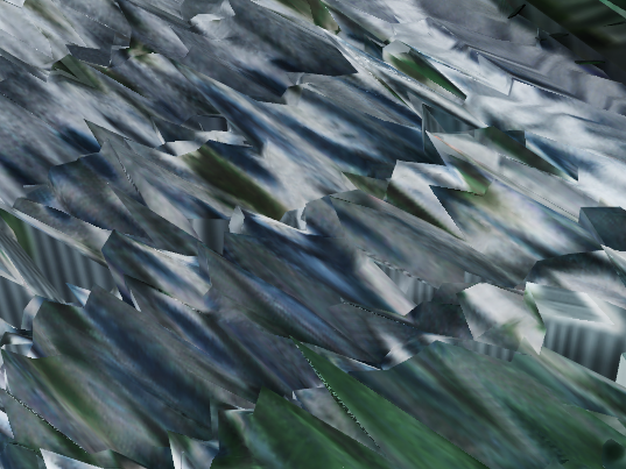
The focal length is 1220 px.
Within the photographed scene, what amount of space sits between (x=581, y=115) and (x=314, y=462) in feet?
0.464

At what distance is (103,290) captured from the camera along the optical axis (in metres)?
0.277

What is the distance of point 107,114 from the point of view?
34.7 cm

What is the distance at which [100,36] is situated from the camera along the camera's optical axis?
38.4cm

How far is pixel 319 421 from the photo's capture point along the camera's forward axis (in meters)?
0.251

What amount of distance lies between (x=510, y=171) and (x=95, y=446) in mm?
127

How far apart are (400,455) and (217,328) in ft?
0.179

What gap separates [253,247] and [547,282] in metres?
0.070

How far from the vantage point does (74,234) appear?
0.311 metres

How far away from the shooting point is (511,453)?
0.260m

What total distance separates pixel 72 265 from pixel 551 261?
0.119 m

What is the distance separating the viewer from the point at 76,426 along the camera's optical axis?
0.878 ft

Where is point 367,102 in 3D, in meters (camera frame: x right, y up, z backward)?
(0.016, 0.038, -0.352)

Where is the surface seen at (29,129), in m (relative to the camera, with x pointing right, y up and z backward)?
(-0.080, 0.030, -0.340)

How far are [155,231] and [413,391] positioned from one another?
0.082m

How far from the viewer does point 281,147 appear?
329 millimetres

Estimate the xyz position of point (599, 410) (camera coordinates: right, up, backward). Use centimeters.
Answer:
(6.1, -3.7, -26.7)

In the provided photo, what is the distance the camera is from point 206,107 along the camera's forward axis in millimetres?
360
